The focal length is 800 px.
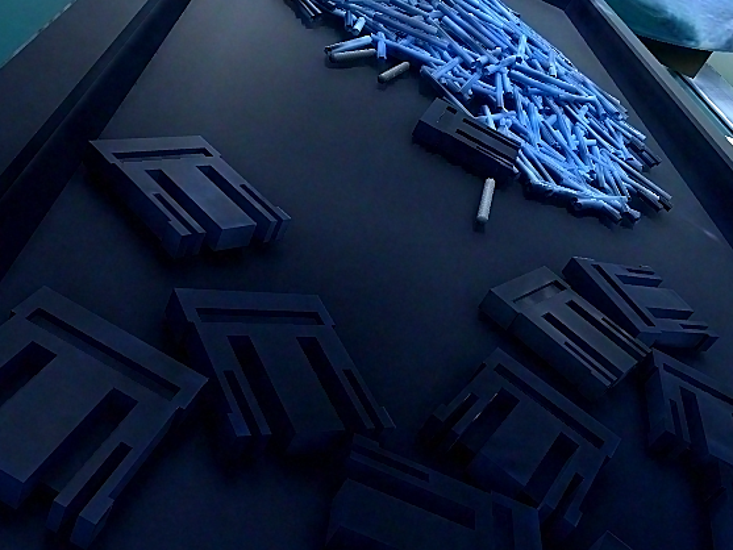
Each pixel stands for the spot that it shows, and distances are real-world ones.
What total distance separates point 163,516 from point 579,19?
1.060ft

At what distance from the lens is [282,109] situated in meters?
0.15

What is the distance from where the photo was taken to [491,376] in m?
0.10

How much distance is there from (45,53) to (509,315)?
70mm

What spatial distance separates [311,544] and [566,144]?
0.14 metres

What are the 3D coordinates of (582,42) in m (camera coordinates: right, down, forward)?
(0.083, -0.089, 0.324)

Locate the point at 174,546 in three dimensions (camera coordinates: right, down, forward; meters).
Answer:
(-0.016, 0.023, 0.064)

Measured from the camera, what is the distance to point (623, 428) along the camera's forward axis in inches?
4.33

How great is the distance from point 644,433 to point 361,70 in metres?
0.11

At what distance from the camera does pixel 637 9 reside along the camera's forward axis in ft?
1.28

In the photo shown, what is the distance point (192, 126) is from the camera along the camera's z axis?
12.5cm

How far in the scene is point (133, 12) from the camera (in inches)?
4.73

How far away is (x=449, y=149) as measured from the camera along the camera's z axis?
16.1 centimetres

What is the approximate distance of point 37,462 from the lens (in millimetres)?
59

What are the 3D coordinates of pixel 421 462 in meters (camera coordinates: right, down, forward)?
(0.006, 0.020, 0.086)

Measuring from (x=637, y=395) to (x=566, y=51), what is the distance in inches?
8.06

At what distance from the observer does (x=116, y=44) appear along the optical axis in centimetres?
11.0
